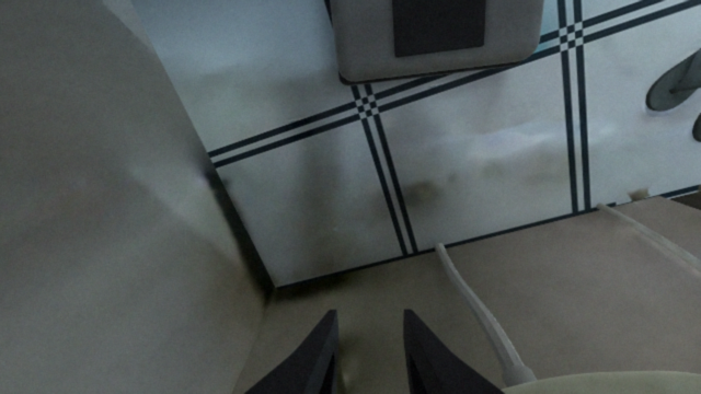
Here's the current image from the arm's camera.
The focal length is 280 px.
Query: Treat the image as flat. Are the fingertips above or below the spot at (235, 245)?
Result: The fingertips appear below the spot at (235, 245) in the image.
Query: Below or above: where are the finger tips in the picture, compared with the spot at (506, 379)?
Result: In the picture, the finger tips are above the spot at (506, 379).
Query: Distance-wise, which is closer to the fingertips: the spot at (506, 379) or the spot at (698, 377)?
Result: Between the spot at (506, 379) and the spot at (698, 377), my fingertips are closest to the spot at (698, 377).
